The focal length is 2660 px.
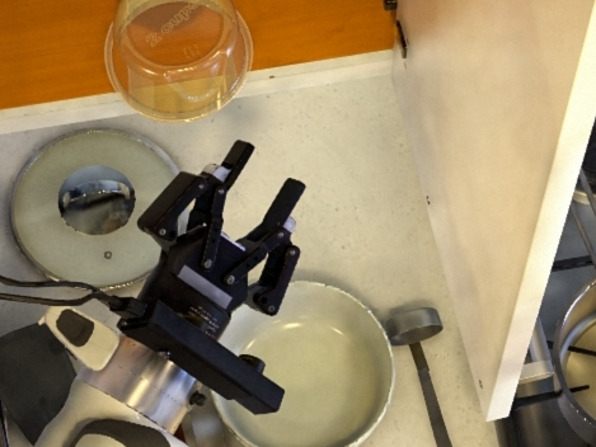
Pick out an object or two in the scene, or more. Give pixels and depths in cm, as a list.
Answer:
- cupboard door (486, 85): 171.2 cm
- clear container (178, 46): 205.0 cm
- small ladle (414, 330): 262.4 cm

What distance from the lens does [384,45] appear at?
6.994 feet

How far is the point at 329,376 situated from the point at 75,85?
590 mm

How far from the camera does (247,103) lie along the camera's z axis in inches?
106.58

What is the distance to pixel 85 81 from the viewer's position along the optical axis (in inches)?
83.51

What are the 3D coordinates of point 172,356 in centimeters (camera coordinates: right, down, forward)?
(-9.4, 9.9, 199.0)

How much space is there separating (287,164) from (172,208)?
2.127 feet

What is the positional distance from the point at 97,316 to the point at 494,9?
108.9 cm

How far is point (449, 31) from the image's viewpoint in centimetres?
181.3

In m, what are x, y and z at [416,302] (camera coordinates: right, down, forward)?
(0.117, 0.079, 2.637)

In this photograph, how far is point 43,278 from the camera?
2646 mm

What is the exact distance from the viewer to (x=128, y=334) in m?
1.975

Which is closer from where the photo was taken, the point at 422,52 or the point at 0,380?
the point at 422,52

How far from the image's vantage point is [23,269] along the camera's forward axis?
2.649 m

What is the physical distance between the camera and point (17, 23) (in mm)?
2138

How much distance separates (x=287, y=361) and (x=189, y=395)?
0.562 metres

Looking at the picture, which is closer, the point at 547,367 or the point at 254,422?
the point at 547,367

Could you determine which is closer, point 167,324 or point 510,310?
point 510,310
